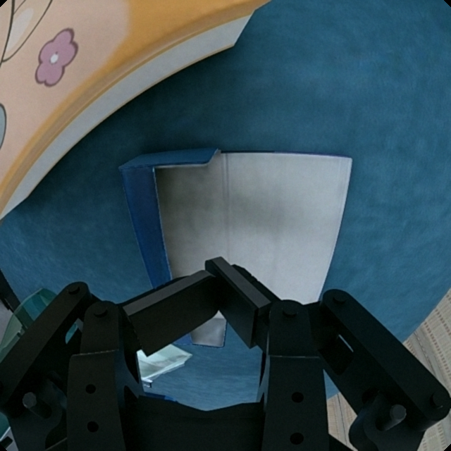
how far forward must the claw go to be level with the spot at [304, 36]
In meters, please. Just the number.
0.040
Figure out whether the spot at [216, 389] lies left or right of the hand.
left
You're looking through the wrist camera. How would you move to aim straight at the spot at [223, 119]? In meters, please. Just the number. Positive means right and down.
+0.003, -0.072
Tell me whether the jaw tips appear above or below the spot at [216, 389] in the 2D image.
above
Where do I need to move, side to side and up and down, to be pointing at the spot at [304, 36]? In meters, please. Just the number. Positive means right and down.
+0.050, -0.128
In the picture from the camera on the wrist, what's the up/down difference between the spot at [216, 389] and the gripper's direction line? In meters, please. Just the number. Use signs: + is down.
+0.372
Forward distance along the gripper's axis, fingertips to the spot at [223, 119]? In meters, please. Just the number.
0.050
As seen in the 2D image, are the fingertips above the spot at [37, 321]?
yes
